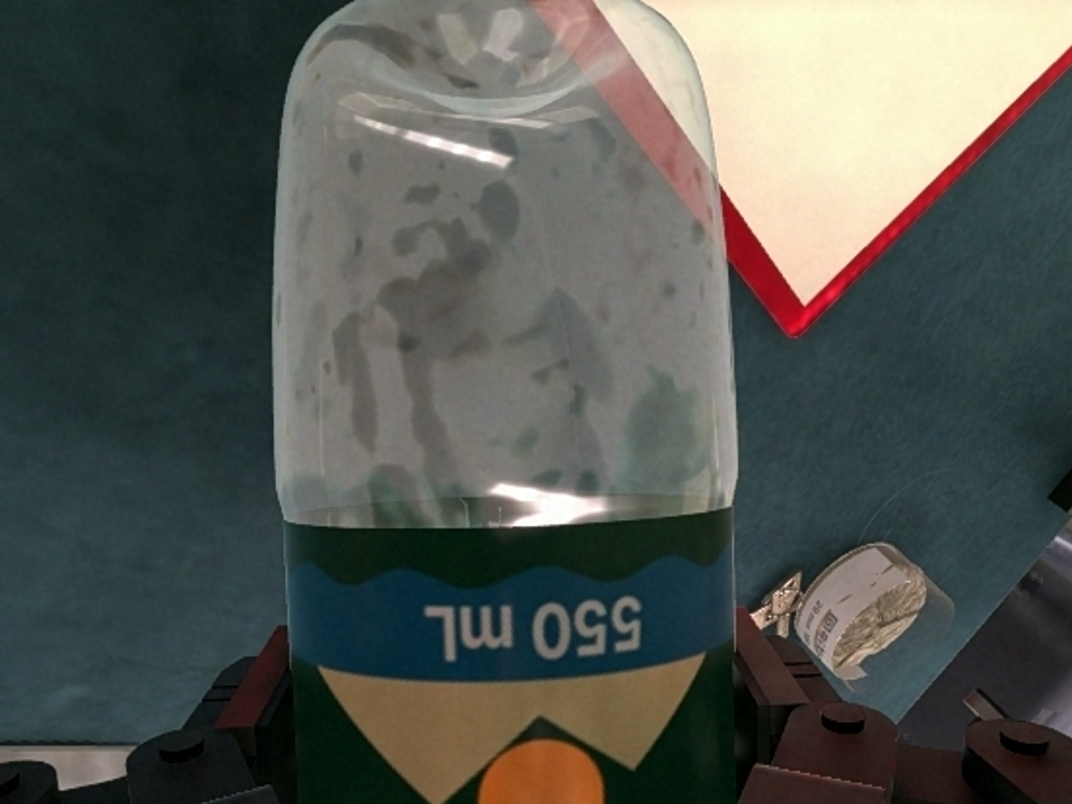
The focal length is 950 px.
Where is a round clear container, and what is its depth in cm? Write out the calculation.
Position in the image: (863, 599)
Edge pixels: (825, 665), (919, 571)
Size in pixels = √((919 - 825)² + (665 - 571)²) = 133 px
Physical size ≈ 5.7 cm
Depth = focal length × physical size / size in pixels = 950 × 5.7 / 133 = 40.7 cm
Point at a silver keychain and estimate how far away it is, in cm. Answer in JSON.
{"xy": [787, 593], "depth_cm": 40.2}
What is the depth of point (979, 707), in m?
0.312
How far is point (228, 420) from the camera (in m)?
0.242
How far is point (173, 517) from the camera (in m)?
0.252
